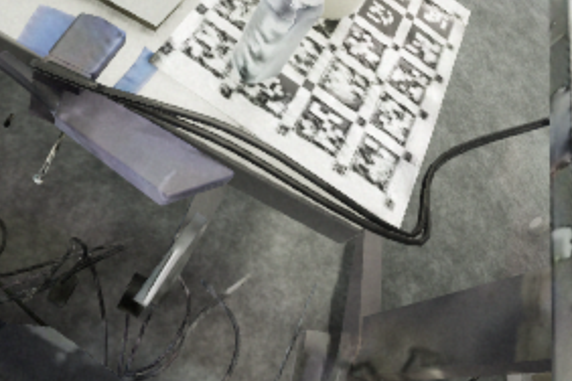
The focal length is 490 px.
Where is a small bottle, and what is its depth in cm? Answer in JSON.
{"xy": [272, 17], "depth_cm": 29.2}
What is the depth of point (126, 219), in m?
1.01
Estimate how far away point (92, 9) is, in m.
0.32
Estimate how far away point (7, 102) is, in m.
1.01
